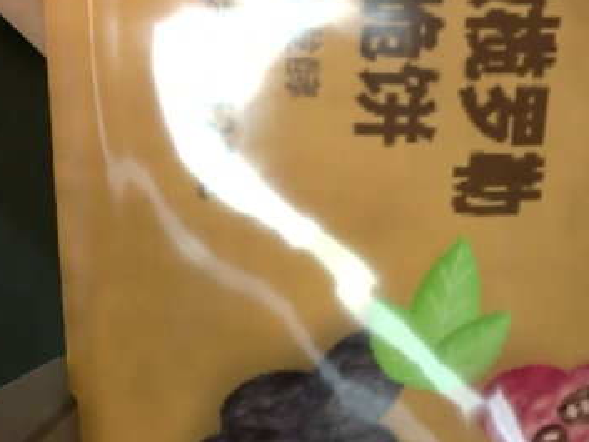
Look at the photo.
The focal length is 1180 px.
Prompt: What depth would a depth sensor at the camera report for the point at x=404, y=437, in inches? Digits only.
Response: 3.7

Prompt: How far does the point at x=271, y=49 lie from the point of view of this shot, in inches? Digits only.
Response: 3.2

Prompt: Does the point at x=232, y=364 lie beyond 5 in of the camera?
Response: nope

Prompt: In the actual world, the point at x=443, y=412 is how far from the point at x=342, y=262, in inches? Digits only.
Response: 0.6

Prompt: What's the camera depth reading for the point at x=342, y=262, in inches? Digits only.
Response: 3.4

Prompt: Report the depth value at the point at x=443, y=412. Report lengths in inches. Digits only.
Response: 3.6

Prompt: What is the depth value of the point at x=249, y=145, in inches? Digits only.
Response: 3.3

